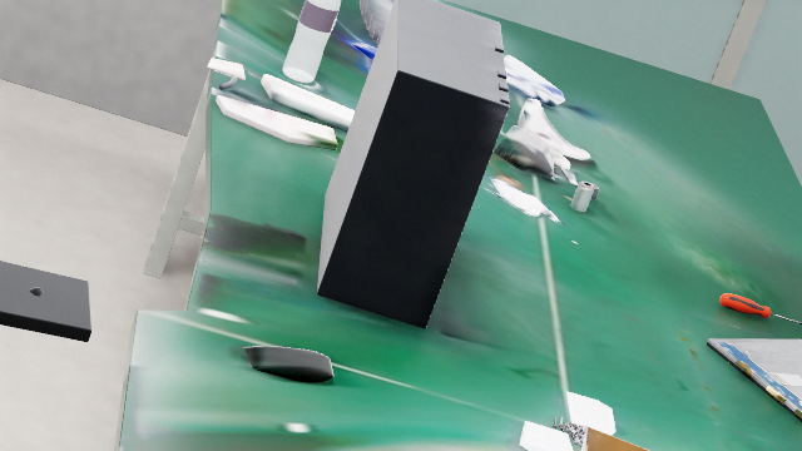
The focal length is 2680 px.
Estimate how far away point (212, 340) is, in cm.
360.1
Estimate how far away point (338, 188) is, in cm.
404.7
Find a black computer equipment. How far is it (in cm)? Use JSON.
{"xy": [425, 143], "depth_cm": 378.0}
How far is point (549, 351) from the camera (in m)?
3.971
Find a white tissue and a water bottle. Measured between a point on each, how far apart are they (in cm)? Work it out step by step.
White tissue: at (518, 197), depth ≈ 453.9 cm
Water bottle: at (322, 16), depth ≈ 467.6 cm
Gap across the image ≈ 46.1 cm
Depth gap = 467.6 - 453.9 = 13.7 cm
Total distance = sqrt(gap across the image^2 + depth gap^2) = sqrt(46.1^2 + 13.7^2) = 48.1 cm
